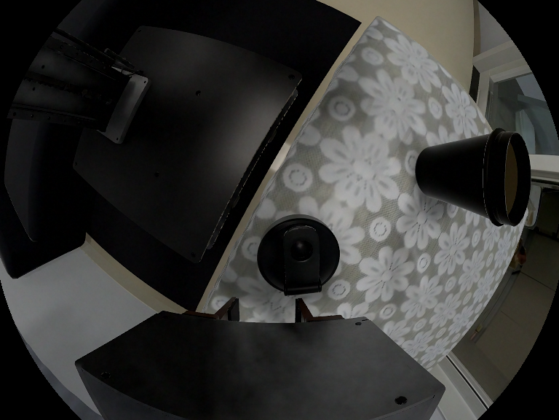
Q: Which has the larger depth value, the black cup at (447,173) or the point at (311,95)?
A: point at (311,95)
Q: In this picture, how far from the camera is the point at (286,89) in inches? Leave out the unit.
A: 13.5
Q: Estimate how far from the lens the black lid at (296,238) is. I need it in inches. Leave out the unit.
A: 6.5
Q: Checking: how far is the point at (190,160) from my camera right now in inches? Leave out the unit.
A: 14.5
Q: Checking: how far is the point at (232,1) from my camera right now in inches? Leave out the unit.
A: 22.5
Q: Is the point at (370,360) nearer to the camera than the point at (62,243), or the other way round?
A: point at (370,360)
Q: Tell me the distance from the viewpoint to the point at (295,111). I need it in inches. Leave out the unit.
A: 27.5
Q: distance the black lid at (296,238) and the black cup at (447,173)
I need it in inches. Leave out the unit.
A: 6.4
